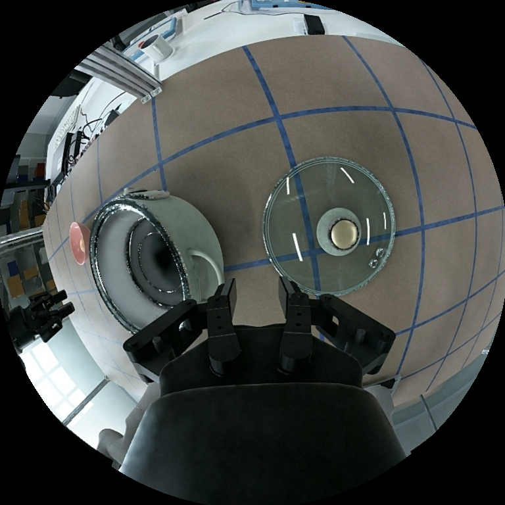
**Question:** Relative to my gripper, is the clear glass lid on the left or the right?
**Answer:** The answer is right.

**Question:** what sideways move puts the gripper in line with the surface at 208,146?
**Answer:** I'd say 8.6 centimeters to the left.

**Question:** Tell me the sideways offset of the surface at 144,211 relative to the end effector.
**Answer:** Approximately 13.1 centimeters to the left.

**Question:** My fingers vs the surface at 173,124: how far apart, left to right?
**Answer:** Close to 16.7 centimeters to the left.

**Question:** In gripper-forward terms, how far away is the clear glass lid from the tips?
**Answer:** Around 10.1 centimeters to go.

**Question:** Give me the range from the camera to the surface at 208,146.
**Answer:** Depth: 27.3 centimeters.

